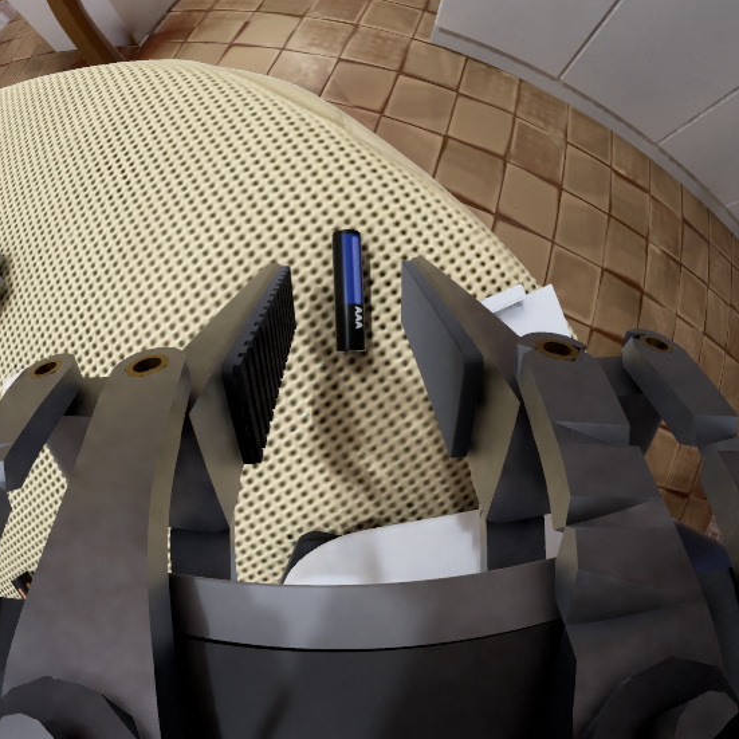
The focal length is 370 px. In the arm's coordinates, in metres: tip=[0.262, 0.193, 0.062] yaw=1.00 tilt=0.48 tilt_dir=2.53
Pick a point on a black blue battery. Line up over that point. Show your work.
Black blue battery: at (346, 244)
Spot straight below the gripper: (346, 300)
Gap right in the image: about 0.001 m
Gap up in the image: about 0.020 m
Image right, in the arm's axes = (cos(yaw), sin(yaw)) = (cos(1.00), sin(1.00)) = (0.540, 0.841)
Image up, in the arm's axes = (-sin(yaw), cos(yaw)) = (-0.841, 0.540)
Move = gap right * image right + gap up * image up = 0.001 * (0.540, 0.841) + 0.020 * (-0.841, 0.540) = (-0.016, 0.012) m
Target = tip + move = (0.262, 0.193) + (-0.016, 0.012) = (0.246, 0.205) m
Length of the move = sqrt((-0.016)^2 + 0.012^2) = 0.02000 m
Lined up before the move (within 0.02 m)? 0.02000 >= 0.02, so no
